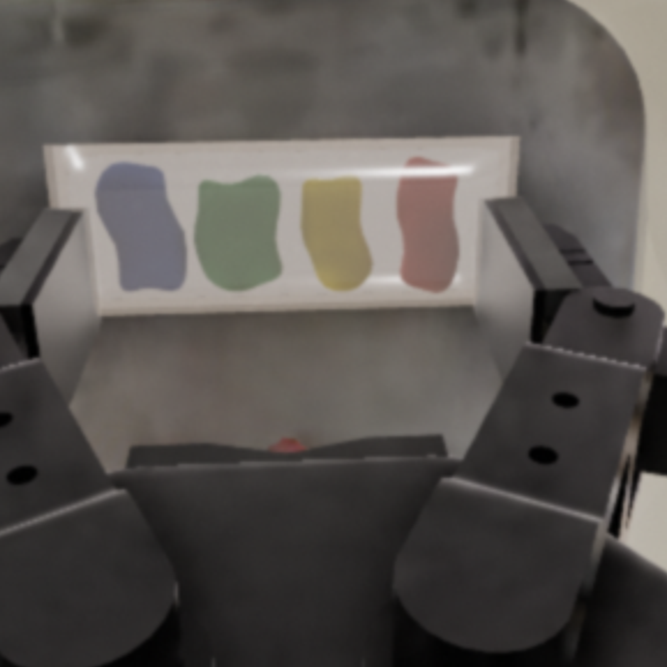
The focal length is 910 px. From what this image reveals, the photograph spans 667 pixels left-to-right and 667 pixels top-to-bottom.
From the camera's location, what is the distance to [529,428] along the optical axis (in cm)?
8.2

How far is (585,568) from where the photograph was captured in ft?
0.21

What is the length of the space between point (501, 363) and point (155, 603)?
88 mm

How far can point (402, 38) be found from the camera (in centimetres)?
14.7

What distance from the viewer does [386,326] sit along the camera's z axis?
171 mm

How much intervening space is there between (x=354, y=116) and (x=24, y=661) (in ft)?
0.37

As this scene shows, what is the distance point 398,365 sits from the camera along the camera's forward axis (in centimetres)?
17.5

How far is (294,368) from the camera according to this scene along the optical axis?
6.84 inches

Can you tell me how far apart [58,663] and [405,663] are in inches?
0.87

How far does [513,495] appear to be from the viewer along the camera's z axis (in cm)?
7.4

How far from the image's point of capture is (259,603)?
0.07m

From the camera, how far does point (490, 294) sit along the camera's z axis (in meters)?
0.15

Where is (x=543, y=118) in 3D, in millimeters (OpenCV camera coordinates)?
(37, -38, 156)

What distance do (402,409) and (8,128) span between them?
88 mm

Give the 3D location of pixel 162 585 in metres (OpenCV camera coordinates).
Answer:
(-0.011, 0.016, 0.063)

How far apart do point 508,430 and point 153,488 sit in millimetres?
32

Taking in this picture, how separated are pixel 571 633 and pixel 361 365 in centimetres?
11.3

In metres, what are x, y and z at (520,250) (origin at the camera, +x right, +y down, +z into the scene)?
(0.027, -0.012, 0.130)
